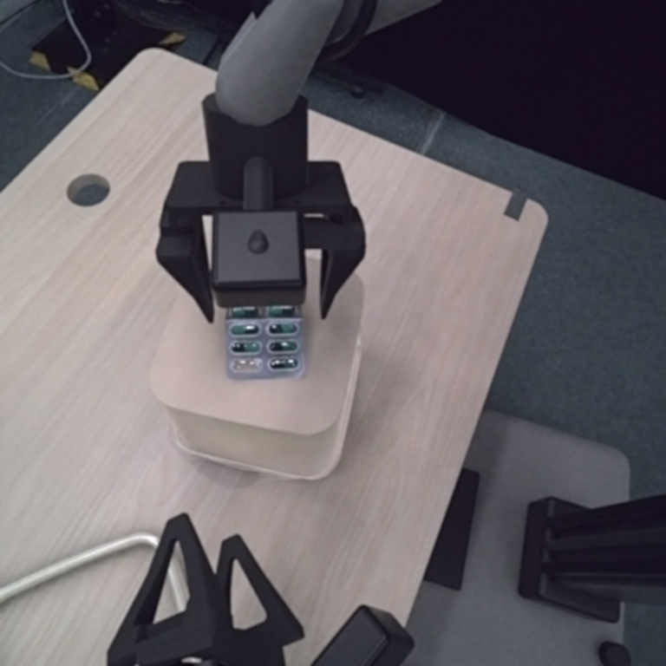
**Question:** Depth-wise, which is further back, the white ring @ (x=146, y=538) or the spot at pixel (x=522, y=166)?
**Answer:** the spot at pixel (x=522, y=166)

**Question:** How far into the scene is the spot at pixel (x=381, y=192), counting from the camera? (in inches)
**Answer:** about 25.3 inches

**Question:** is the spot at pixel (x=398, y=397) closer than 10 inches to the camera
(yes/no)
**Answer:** no

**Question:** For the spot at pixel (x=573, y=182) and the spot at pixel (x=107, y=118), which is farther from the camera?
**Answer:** the spot at pixel (x=573, y=182)

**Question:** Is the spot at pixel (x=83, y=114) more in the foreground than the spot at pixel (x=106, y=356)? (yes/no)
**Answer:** no

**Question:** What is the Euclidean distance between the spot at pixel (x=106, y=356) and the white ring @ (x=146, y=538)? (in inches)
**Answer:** about 7.5 inches

